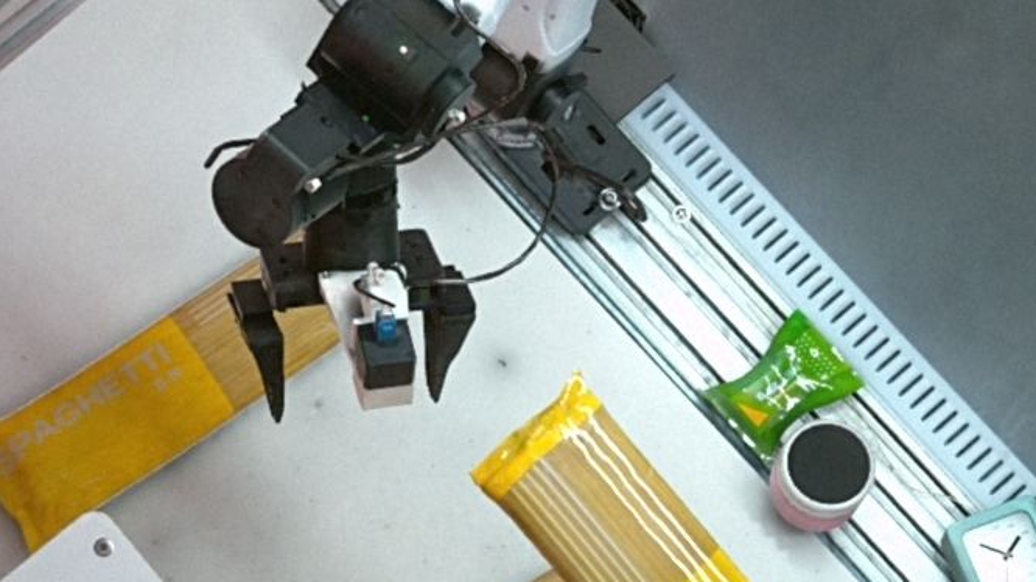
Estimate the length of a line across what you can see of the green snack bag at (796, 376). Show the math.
Physical size ≈ 8.6 cm
Opposite edges: (736, 430), (833, 345)
Apparent size = √((833 - 736)² + (430 - 345)²) = 129 px
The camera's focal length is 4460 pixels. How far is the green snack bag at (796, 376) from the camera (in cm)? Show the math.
Depth = focal length · physical size / apparent size = 4460 · 8.6 / 129 = 297.3 cm
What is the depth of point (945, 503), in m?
2.91
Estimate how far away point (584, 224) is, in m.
2.92
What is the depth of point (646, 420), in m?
2.90
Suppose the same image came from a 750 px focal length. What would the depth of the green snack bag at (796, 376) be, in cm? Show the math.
Depth = focal length · physical size / apparent size = 750 · 8.6 / 129 = 50.0 cm
